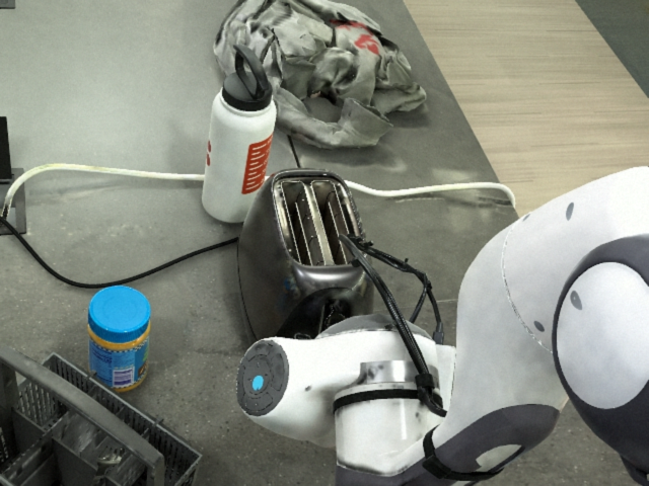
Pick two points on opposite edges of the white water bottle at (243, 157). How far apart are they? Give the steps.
Actual span ≈ 8.9 cm
Edges: (207, 153), (267, 161)
Span in pixels = √((267 − 207)² + (161 − 153)²) = 61 px
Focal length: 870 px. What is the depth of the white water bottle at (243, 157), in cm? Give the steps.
Depth = focal length × actual span ÷ span in pixels = 870 × 8.9 ÷ 61 = 126.9 cm
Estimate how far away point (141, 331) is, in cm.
103.7
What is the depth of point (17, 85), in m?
1.468
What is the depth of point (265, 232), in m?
1.128
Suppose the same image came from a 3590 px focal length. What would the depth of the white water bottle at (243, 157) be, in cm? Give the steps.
Depth = focal length × actual span ÷ span in pixels = 3590 × 8.9 ÷ 61 = 523.8 cm
